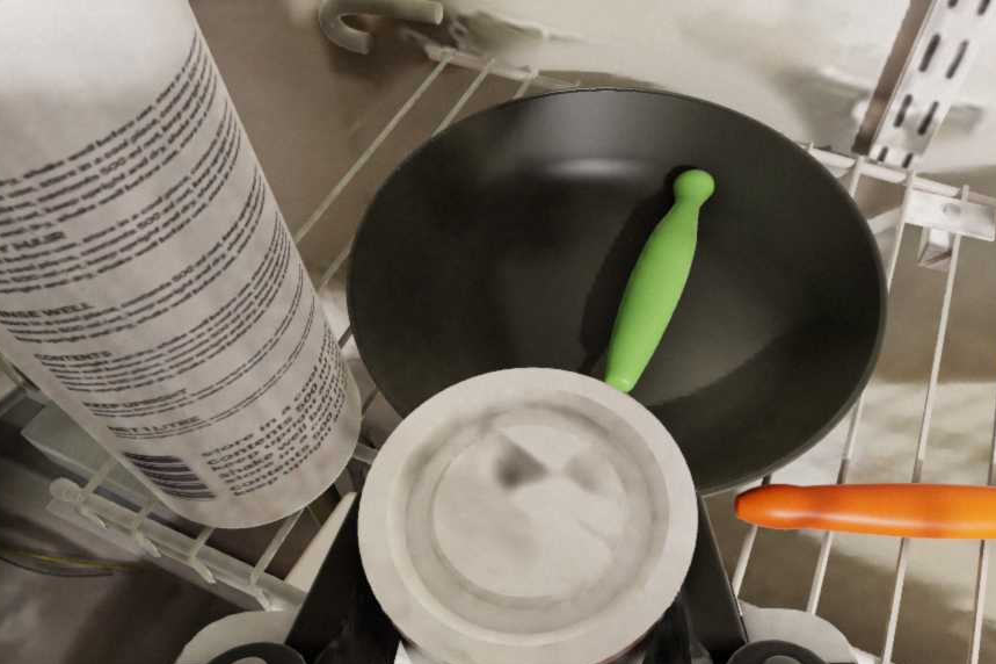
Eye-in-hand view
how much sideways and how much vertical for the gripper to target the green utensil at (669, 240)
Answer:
The end effector points straight at the green utensil at (669, 240) after shifting 48 millimetres right and 11 millimetres up.
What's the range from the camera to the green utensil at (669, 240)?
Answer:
From where the picture was taken, the green utensil at (669, 240) is about 309 millimetres away.
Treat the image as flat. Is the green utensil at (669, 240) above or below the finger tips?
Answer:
The green utensil at (669, 240) appears above the finger tips in the image.
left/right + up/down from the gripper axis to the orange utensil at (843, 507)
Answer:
Aligning the claw with the orange utensil at (843, 507) in the end effector's frame takes 100 millimetres right and 66 millimetres down.
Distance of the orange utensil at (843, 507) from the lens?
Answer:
Measured from the camera, the orange utensil at (843, 507) is 261 millimetres away.
